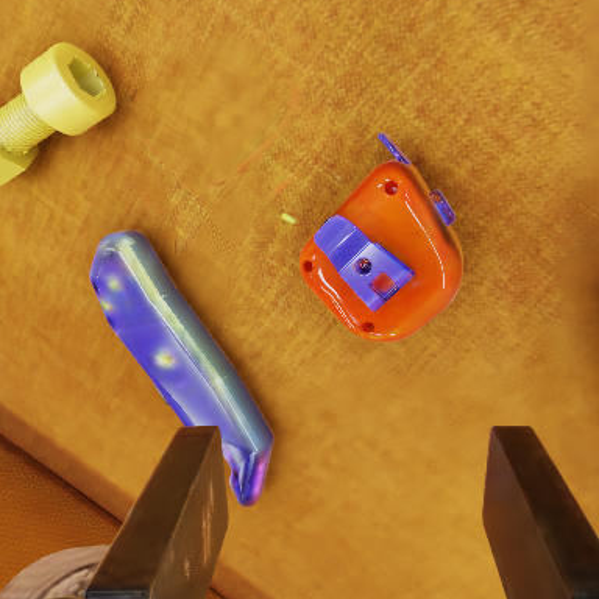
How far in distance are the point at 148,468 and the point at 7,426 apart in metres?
0.095

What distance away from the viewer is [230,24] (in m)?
0.205

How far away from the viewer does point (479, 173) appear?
19.2 cm

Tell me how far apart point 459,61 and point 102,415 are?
0.245m

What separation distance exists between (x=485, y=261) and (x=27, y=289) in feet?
0.727

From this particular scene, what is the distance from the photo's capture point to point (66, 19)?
0.737 feet

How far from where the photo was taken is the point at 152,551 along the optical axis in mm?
64

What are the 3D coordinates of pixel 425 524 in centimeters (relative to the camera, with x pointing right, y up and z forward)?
(6.4, -11.2, 24.6)

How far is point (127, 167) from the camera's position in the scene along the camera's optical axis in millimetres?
236

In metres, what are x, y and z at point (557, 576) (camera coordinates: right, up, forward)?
(0.031, -0.032, 0.056)

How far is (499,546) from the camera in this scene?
0.263 feet

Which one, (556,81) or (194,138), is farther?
(194,138)

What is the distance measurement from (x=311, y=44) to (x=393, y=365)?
0.432 ft

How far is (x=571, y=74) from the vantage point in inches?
6.83

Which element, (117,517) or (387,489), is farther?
(117,517)

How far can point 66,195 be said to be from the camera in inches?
9.83
